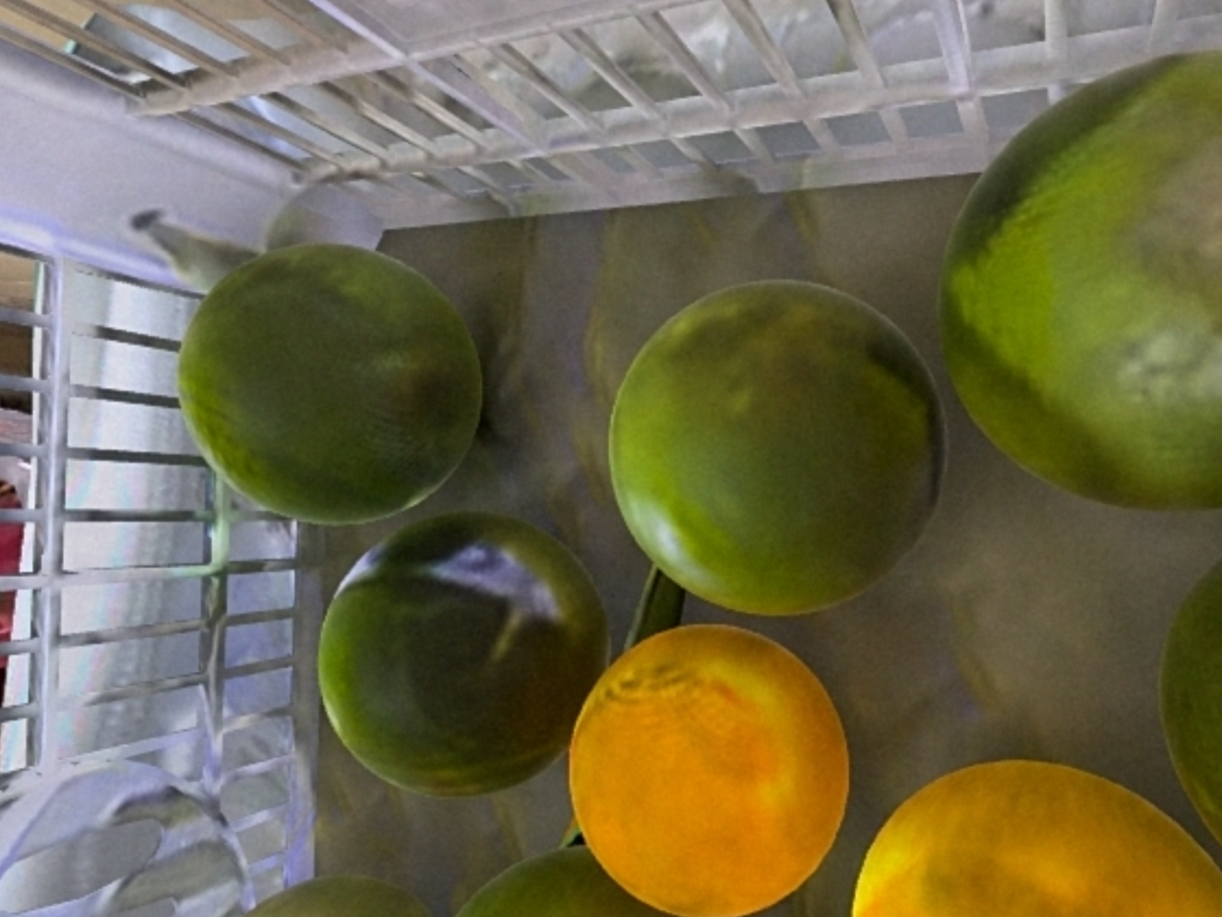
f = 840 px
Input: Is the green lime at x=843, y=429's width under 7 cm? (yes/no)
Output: Yes
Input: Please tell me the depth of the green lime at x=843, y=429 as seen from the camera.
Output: About 12.1 cm from the camera.
